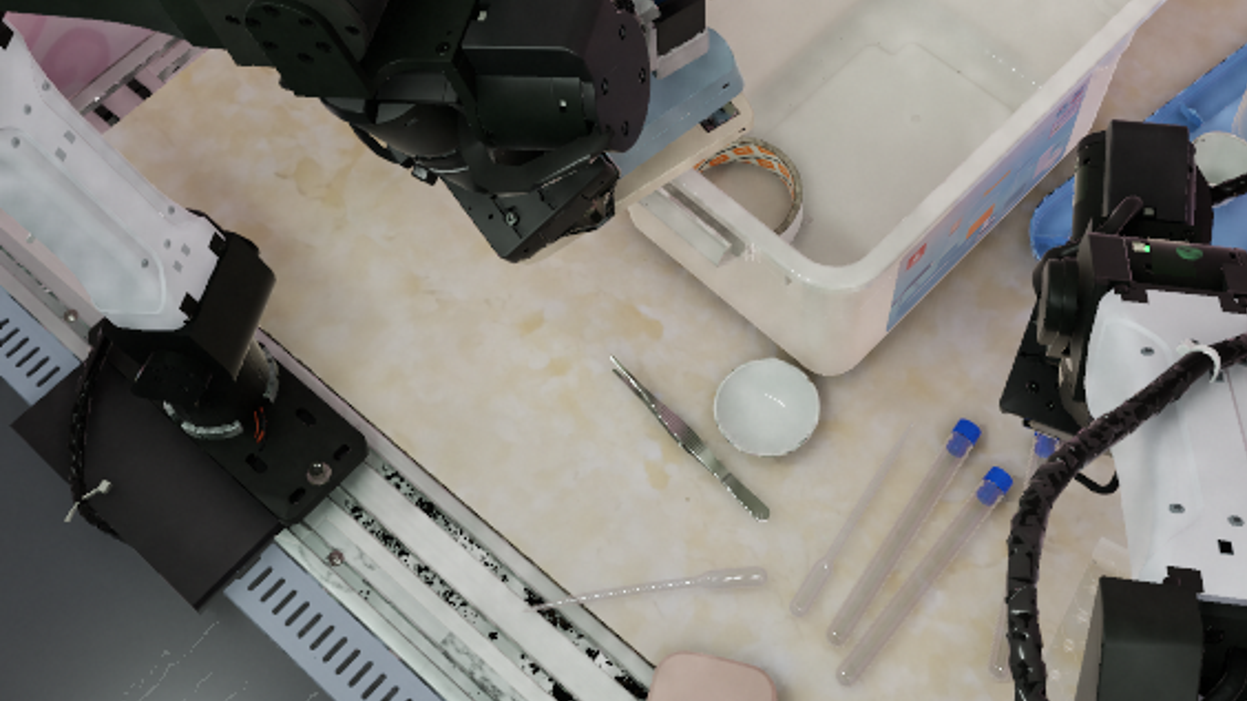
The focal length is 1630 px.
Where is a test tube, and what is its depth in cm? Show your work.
Pixel: (956, 531)
Edges: (839, 685), (995, 484)
Apparent size = √((995 - 839)² + (685 - 484)²) = 254 px
Physical size ≈ 15.1 cm
Depth = focal length × physical size / apparent size = 1630 × 15.1 / 254 = 96.9 cm
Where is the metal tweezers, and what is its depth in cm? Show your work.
Pixel: (655, 407)
Edges: (630, 381), (768, 519)
Apparent size = √((768 - 630)² + (519 - 381)²) = 195 px
Physical size ≈ 11.9 cm
Depth = focal length × physical size / apparent size = 1630 × 11.9 / 195 = 99.5 cm
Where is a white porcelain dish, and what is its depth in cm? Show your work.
Pixel: (763, 416)
Edges: (714, 407), (820, 407)
Apparent size = 820 - 714 = 106 px
Physical size ≈ 6.4 cm
Depth = focal length × physical size / apparent size = 1630 × 6.4 / 106 = 98.4 cm
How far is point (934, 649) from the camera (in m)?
0.93
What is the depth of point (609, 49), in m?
0.62
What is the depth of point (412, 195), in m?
1.11
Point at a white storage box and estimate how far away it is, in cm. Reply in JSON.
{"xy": [892, 36], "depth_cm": 116.7}
